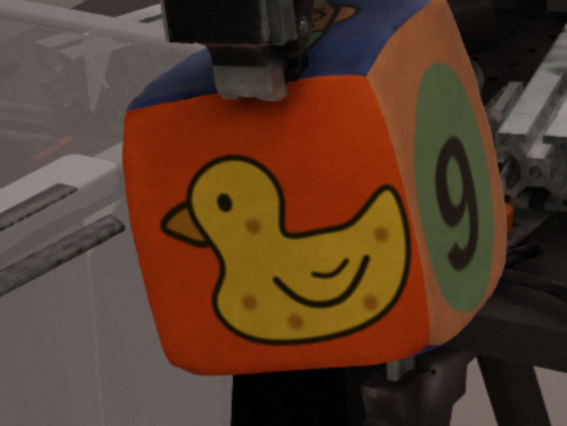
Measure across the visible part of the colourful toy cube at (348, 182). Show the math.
Actual size ~ 10.5 cm
Endpoints: (130, 226), (494, 153)
Size in pixels = sqrt((494 - 130)**2 + (226 - 153)**2) = 371 px
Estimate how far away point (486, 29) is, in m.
1.427
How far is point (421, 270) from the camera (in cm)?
65.4
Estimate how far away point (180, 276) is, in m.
0.678
